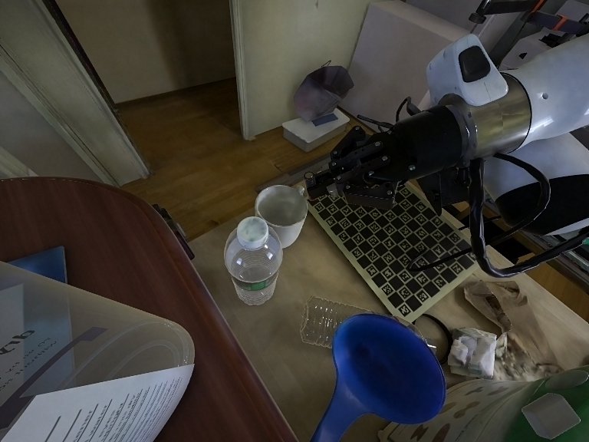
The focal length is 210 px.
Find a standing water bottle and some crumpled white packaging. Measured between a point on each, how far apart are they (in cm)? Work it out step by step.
Standing water bottle: at (249, 285), depth ≈ 23.7 cm
Crumpled white packaging: at (461, 357), depth ≈ 30.1 cm
Difference across the image ≈ 31.3 cm
Depth difference = 30.1 − 23.7 = 6.4 cm
Distance = √(difference across the image² + depth difference²) = √(31.3² + 6.4²) = 31.9 cm
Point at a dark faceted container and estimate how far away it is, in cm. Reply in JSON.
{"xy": [325, 90], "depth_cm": 157.1}
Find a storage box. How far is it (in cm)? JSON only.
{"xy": [334, 132], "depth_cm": 204.8}
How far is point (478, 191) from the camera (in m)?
0.218
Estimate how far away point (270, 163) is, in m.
1.796
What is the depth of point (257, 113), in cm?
179.3
